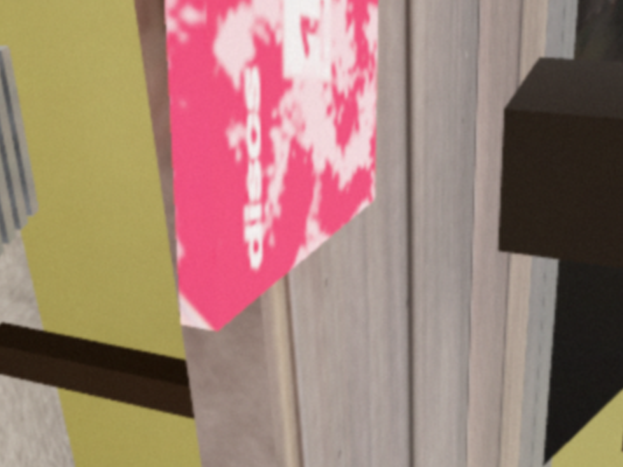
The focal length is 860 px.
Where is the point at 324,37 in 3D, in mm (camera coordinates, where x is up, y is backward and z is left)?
(42, -185, -3)

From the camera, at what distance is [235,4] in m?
0.148

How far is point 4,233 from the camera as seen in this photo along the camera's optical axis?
0.105 metres

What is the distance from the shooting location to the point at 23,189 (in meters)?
0.112

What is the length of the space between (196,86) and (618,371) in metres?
0.718

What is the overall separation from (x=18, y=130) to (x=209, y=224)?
4.8 centimetres

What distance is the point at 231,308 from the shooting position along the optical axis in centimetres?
16.2

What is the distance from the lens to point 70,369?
1038mm

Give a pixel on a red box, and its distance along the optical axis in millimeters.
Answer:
(294, 11), 170 millimeters

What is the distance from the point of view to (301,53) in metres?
0.176

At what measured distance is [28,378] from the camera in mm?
1076

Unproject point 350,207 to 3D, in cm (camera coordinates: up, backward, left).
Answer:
(0.7, -21.4, -1.0)

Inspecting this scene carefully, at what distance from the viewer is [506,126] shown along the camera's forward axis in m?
0.427
